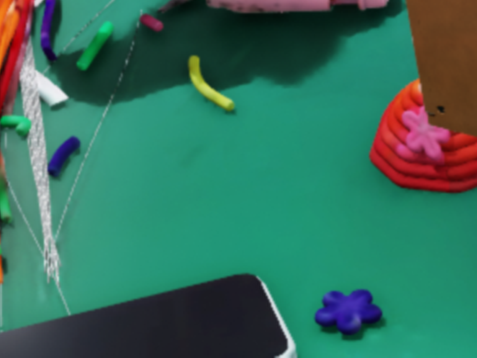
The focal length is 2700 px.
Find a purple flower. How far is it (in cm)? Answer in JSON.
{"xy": [342, 311], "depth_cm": 131.2}
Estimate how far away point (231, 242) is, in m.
1.38
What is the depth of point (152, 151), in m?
1.46
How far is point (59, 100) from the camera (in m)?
1.51
